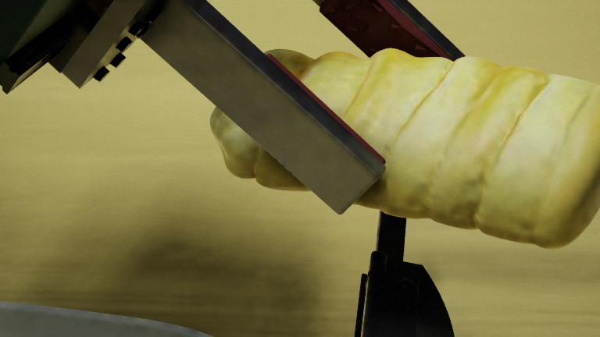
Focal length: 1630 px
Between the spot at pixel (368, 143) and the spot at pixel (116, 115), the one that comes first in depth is the spot at pixel (368, 143).
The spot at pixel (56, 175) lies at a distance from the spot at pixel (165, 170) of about 4.2 centimetres.
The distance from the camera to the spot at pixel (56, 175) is 62.8 centimetres.
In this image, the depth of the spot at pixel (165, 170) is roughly 62.8 centimetres.
